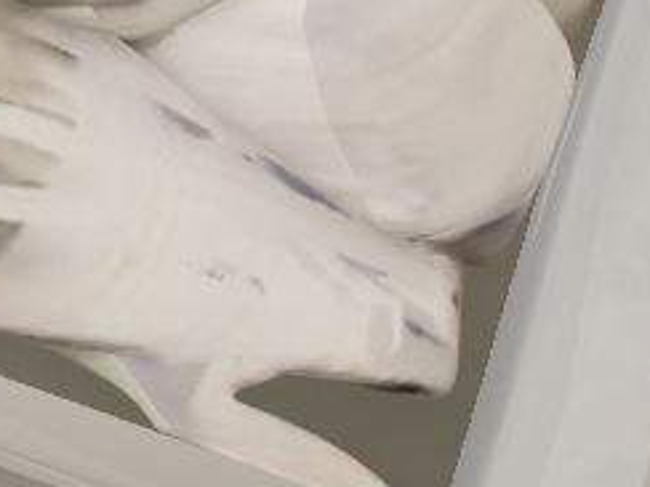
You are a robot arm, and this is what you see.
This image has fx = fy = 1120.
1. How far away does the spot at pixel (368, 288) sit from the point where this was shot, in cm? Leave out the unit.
32.0
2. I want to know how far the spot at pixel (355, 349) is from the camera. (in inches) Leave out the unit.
12.2
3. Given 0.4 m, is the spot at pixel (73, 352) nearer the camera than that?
Yep
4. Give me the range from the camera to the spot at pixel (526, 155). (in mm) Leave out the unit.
324
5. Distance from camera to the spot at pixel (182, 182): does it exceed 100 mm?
Yep
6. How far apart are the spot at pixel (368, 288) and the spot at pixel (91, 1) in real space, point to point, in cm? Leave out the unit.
12.4
